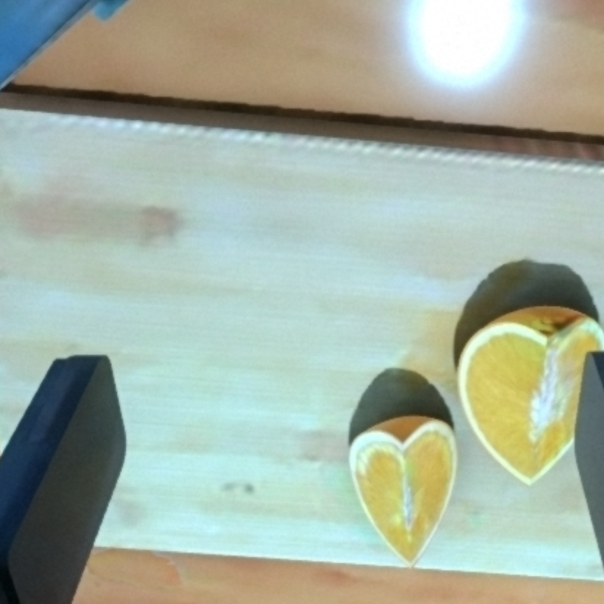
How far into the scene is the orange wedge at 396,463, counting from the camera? 354mm
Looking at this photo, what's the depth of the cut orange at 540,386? 316mm
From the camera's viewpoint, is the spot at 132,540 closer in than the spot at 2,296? no
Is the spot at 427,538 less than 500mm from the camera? yes
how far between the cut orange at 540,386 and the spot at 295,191 121mm
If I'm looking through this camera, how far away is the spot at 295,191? 323mm
